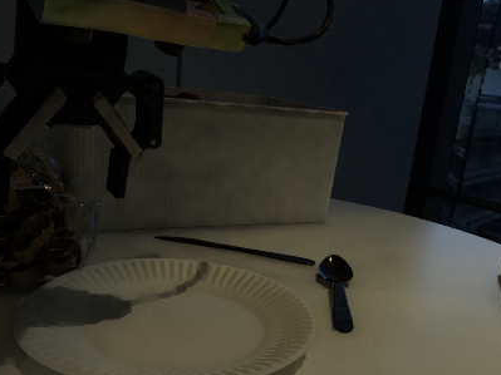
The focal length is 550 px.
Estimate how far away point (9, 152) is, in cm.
38.1
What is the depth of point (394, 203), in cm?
197.9
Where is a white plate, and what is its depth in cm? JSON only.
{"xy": [117, 305], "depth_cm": 46.1}
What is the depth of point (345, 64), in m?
1.593
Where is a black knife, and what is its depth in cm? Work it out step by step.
Location: (188, 240)
Endpoints: (159, 235), (315, 263)
Apparent size = sqrt((315 - 159)^2 + (263 - 235)^2) = 158 px
Actual size ≈ 18.7 cm
Distance = focal length * actual size / apparent size = 550 * 18.7 / 158 = 65.1 cm
